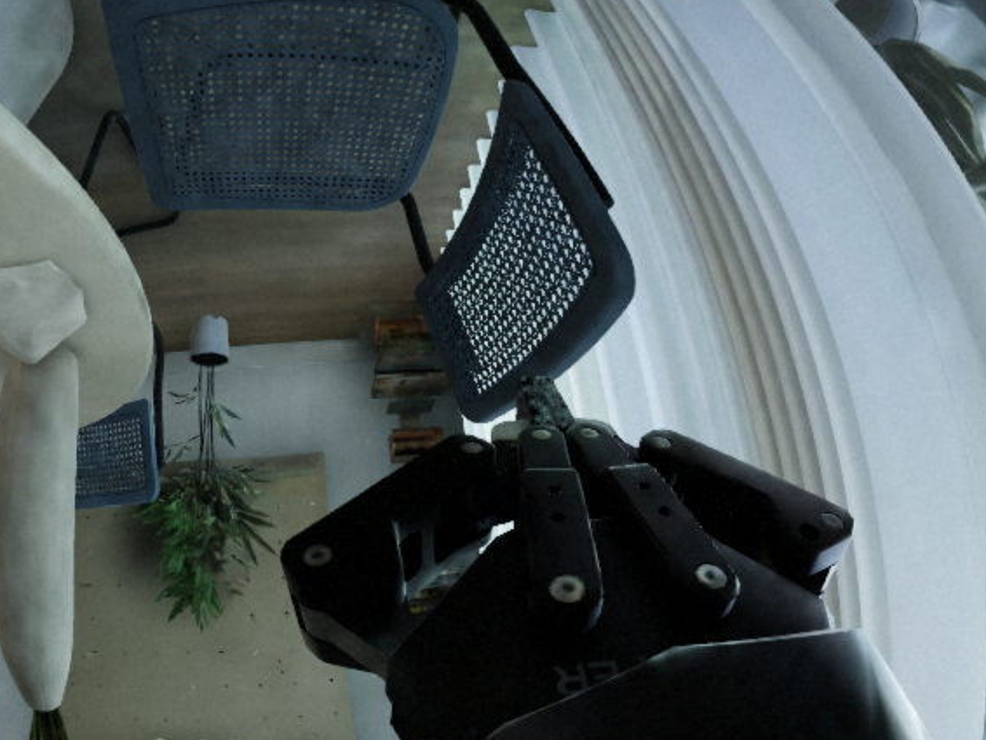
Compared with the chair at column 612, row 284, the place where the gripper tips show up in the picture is lower.
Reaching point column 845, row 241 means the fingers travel 29.1 centimeters right, 5.9 centimeters up and 17.9 centimeters forward.
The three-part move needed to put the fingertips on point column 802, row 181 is 27.5 centimeters right, 9.9 centimeters up and 22.8 centimeters forward.
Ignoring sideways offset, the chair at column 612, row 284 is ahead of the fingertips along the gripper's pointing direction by 25.5 centimeters.
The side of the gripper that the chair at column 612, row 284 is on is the right.
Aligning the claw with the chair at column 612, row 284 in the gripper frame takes 11.7 centimeters right and 1.4 centimeters down.
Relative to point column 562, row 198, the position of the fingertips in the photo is lower.
